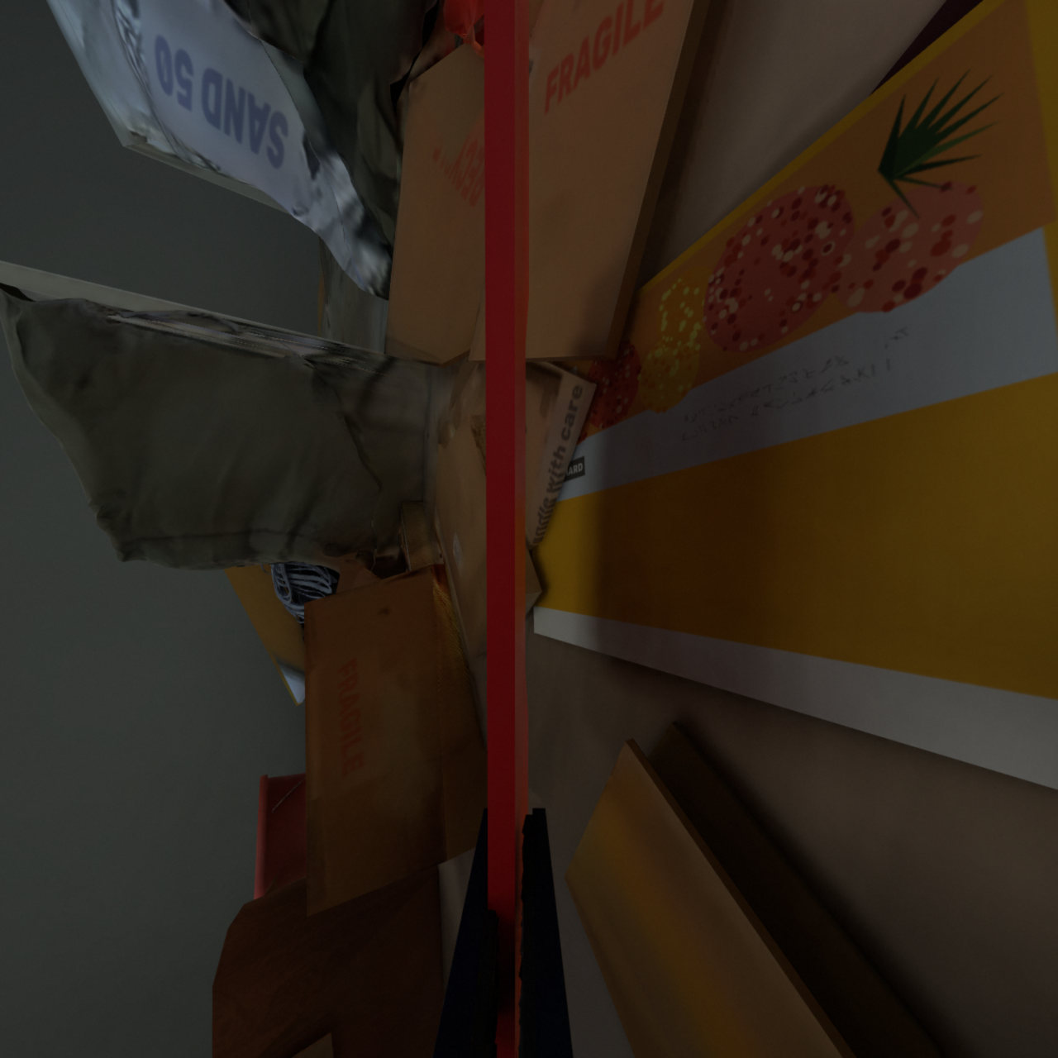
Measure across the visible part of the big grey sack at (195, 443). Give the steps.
Actual span ≈ 42.8 cm
Opposite edges: (166, 566), (227, 315)
Span in pixels = √((227 - 166)² + (566 - 315)²) = 258 px
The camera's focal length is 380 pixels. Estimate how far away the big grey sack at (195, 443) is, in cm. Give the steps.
Depth = focal length × actual span / span in pixels = 380 × 42.8 / 258 = 63.0 cm
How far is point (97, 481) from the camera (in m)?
0.553
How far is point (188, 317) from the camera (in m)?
0.589
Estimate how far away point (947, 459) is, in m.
0.153
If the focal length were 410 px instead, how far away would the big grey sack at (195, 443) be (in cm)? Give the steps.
Depth = focal length × actual span / span in pixels = 410 × 42.8 / 258 = 68.0 cm
